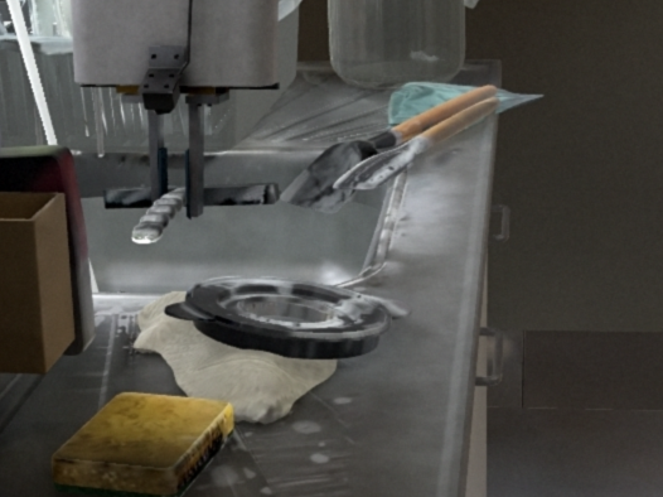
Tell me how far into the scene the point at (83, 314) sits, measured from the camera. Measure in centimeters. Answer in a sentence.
I'd say 100cm.
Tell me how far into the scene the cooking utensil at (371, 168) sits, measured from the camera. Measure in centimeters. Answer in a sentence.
I'd say 154cm.
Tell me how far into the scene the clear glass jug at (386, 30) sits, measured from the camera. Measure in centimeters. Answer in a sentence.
I'd say 186cm.
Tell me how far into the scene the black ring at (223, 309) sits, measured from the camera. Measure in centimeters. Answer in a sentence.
I'd say 110cm.
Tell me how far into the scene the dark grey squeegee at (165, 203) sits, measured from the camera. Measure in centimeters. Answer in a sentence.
I'd say 135cm.
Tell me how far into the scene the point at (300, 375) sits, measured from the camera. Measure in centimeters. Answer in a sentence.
I'd say 106cm.
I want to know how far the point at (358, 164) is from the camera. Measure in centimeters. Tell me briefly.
About 157cm.
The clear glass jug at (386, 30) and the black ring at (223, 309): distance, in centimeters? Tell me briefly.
Looks like 82cm.
